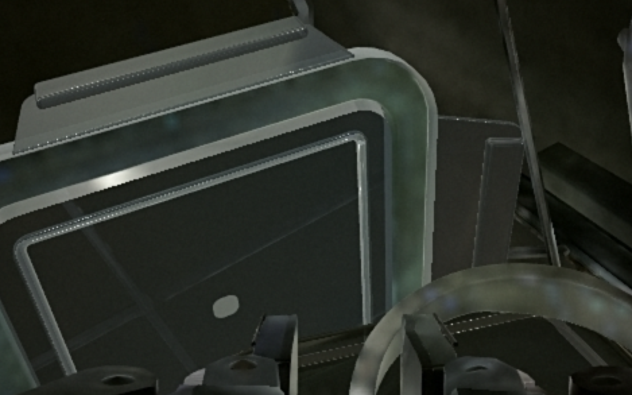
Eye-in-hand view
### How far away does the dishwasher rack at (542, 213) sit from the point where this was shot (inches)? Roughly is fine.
Approximately 8 in

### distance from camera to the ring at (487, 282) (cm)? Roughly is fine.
Approximately 19 cm

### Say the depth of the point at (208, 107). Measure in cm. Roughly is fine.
Approximately 17 cm

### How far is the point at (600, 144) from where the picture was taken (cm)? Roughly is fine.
Approximately 25 cm

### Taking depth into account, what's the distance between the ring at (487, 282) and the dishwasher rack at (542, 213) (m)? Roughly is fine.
Approximately 0.04 m

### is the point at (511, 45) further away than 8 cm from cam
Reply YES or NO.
YES

